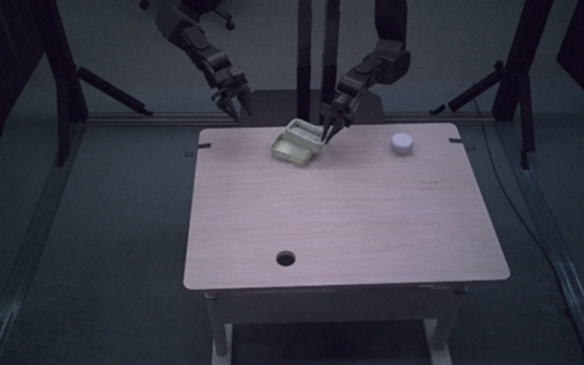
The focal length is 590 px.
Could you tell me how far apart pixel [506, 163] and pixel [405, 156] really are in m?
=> 1.08
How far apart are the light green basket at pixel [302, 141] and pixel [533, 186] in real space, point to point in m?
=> 1.29
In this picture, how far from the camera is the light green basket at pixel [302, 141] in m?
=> 1.69
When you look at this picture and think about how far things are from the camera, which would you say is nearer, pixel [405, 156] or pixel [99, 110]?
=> pixel [405, 156]
